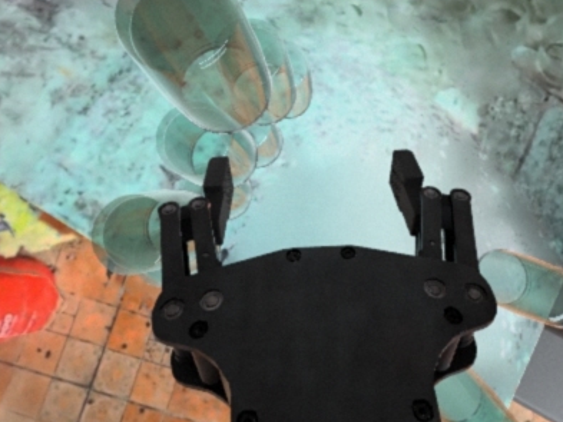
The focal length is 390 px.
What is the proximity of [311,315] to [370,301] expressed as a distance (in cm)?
1.6

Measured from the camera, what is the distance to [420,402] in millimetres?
93

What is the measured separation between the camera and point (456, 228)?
127 millimetres

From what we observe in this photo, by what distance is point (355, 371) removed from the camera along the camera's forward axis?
0.096 meters

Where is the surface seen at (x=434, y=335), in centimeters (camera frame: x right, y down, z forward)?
(3.8, 2.9, 10.0)

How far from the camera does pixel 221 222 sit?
145mm

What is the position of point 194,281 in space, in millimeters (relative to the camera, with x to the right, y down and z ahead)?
(-23, 17, 117)

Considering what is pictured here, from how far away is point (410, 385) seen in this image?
3.68 inches

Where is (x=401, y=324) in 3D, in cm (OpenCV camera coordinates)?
(3.1, 2.6, 10.3)

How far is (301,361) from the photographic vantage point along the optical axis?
9.9 centimetres

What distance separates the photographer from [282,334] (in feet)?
0.341

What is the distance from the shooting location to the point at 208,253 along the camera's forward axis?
12.9 cm

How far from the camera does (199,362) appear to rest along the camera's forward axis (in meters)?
0.112
